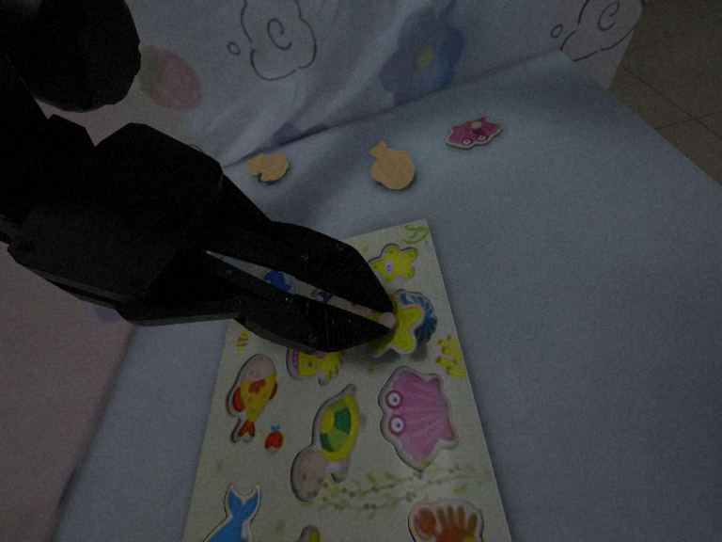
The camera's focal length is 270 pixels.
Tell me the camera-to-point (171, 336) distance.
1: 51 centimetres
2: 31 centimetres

2: 31 centimetres

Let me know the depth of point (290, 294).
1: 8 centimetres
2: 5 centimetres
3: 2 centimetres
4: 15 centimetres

4: 15 centimetres

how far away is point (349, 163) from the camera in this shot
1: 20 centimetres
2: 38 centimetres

2: 38 centimetres

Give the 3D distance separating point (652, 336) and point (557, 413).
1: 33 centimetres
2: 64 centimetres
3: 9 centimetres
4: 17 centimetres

3: 9 centimetres

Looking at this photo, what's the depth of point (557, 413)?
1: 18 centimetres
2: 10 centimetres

1: 18 centimetres

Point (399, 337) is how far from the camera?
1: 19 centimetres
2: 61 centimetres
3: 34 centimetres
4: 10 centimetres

1: 19 centimetres

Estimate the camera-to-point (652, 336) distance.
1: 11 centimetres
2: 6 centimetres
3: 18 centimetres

3: 18 centimetres

